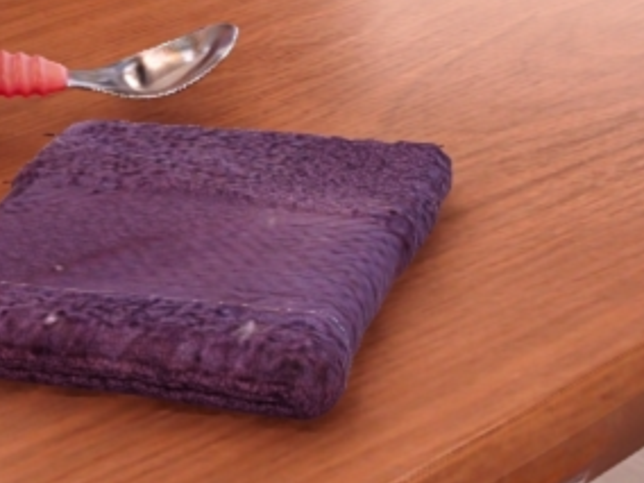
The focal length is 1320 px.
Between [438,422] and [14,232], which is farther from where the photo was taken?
[14,232]

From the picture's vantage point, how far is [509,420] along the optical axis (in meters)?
0.253

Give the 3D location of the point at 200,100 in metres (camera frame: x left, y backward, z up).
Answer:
(0.037, -0.400, 0.043)

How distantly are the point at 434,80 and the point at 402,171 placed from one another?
3.74 inches

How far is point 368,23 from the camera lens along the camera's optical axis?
1.488 feet

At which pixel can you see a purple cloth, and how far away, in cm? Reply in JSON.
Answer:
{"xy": [261, 302], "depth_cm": 26.2}

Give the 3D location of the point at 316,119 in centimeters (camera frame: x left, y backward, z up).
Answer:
(0.2, -38.3, 3.5)

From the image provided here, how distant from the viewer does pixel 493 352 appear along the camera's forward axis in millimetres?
274

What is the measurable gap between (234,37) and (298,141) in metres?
0.063

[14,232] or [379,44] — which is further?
[379,44]

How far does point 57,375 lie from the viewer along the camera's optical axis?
260 millimetres

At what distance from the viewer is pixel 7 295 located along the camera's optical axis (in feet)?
0.871

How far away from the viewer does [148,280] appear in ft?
0.893

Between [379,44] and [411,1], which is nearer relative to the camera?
[379,44]

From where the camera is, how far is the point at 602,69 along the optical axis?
406 millimetres

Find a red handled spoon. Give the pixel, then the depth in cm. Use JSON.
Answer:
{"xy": [168, 71], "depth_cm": 38.5}

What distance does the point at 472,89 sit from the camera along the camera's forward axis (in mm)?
397

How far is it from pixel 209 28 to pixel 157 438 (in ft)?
0.564
